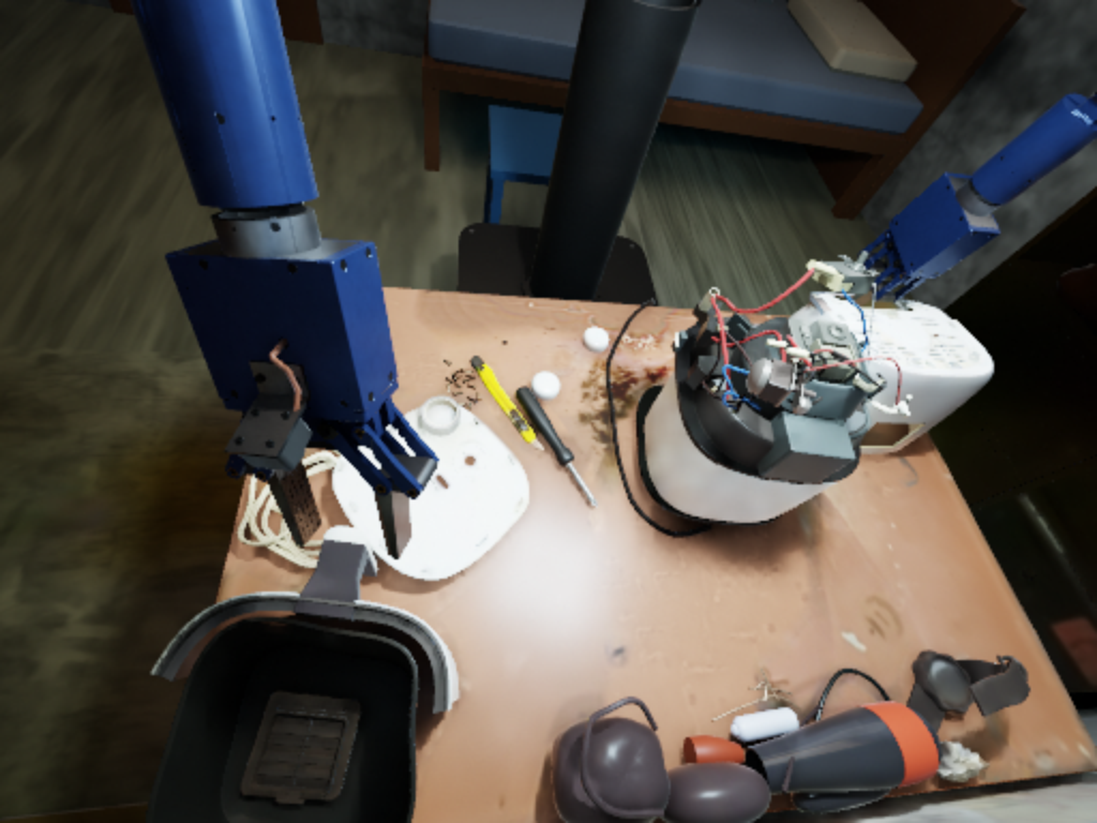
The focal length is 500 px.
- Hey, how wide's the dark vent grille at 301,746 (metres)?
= 0.079
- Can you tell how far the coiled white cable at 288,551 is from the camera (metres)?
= 0.495
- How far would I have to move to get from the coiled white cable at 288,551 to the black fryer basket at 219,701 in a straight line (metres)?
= 0.135
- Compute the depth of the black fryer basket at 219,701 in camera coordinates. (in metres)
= 0.396
